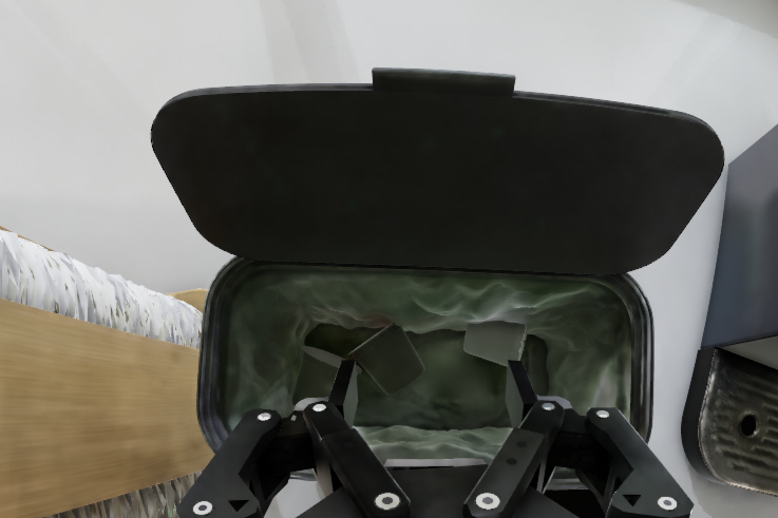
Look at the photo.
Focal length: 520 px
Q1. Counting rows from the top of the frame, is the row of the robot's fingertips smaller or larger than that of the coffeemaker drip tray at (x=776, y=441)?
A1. Smaller

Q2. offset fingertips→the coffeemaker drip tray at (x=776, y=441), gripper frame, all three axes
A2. 34.7 centimeters right; 17.0 centimeters down; 14.7 centimeters forward

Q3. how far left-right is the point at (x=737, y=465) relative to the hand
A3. 29.6 centimeters right

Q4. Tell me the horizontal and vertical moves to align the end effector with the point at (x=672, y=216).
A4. 10.9 centimeters right; 6.9 centimeters up

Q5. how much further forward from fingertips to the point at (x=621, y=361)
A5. 5.2 centimeters

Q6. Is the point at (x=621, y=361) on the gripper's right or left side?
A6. Right

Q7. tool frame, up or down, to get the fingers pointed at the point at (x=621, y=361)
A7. Down

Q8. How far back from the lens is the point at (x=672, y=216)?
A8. 21.3 centimeters

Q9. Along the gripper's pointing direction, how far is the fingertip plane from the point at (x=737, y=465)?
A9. 13.7 centimeters

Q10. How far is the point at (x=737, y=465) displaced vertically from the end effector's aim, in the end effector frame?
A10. 18.5 centimeters down

